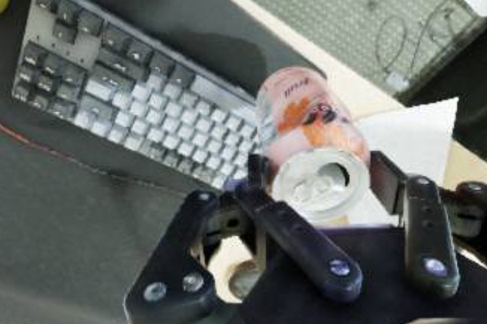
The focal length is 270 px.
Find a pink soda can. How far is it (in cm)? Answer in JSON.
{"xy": [323, 188], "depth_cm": 15.5}
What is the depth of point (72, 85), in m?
0.291
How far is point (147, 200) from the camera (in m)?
0.418
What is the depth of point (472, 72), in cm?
96.0
